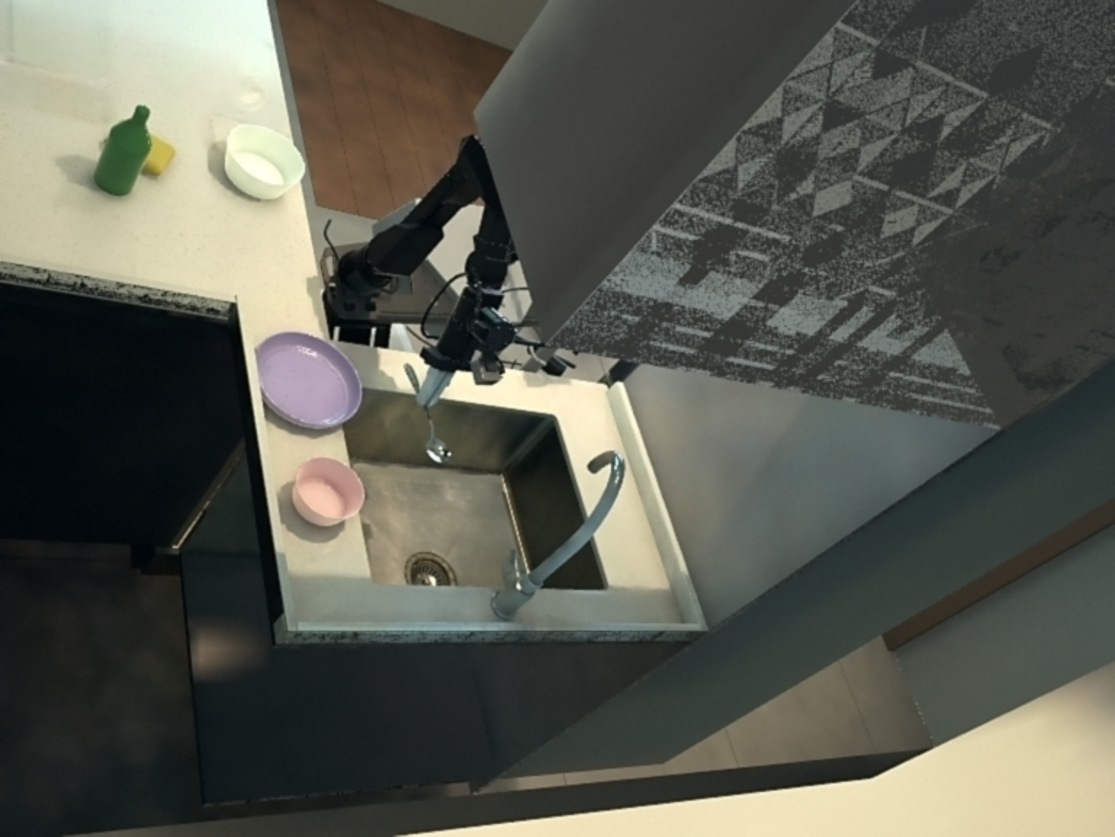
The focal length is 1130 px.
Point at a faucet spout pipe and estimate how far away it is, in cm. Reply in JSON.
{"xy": [610, 497], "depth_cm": 176.9}
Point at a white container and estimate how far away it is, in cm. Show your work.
Location: (278, 160)
Opposite edges: (230, 132), (287, 188)
Apparent size = √((287 - 230)² + (188 - 132)²) = 80 px
Real size ≈ 15.5 cm
Depth = focal length × real size / apparent size = 1130 × 15.5 / 80 = 218.9 cm
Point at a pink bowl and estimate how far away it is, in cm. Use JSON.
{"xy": [330, 491], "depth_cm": 186.9}
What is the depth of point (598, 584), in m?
2.14
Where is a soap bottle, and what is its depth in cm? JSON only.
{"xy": [134, 153], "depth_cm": 190.5}
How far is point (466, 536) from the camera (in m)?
2.27
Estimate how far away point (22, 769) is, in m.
2.19
